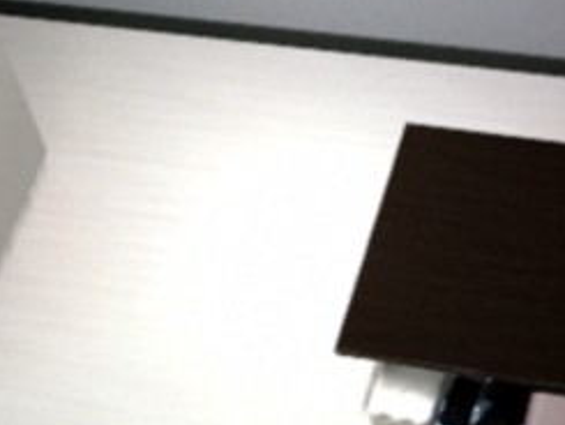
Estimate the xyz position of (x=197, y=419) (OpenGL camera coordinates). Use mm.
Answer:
(-228, -552, -4938)

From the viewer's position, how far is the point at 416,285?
4.158 m

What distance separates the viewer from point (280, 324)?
5.080m

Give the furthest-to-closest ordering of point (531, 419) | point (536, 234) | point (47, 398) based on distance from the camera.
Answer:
1. point (47, 398)
2. point (536, 234)
3. point (531, 419)

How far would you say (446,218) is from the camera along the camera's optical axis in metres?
4.257

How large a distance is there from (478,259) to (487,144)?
0.334m

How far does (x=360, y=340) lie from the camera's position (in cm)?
409.3

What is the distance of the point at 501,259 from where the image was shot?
4.163 metres

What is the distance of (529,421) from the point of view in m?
3.935

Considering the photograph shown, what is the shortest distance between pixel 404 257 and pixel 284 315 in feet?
3.100

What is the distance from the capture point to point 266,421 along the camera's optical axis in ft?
16.077

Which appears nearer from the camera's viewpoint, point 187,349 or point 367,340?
point 367,340

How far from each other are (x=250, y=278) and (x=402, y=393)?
115.0cm

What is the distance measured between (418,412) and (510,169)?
0.633 meters

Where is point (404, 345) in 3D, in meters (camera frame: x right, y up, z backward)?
(0.270, -0.293, -4.067)

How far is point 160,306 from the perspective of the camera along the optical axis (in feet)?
16.997

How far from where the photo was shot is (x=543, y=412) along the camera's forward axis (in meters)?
3.939

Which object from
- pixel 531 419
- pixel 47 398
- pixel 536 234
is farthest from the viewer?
pixel 47 398

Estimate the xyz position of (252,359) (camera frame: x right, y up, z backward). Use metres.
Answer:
(-0.082, -0.399, -5.026)

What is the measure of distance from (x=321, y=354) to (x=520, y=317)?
103.7 centimetres

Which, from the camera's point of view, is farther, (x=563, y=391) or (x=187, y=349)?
(x=187, y=349)

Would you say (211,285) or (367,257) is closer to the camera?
(367,257)

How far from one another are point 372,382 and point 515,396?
1.151 feet
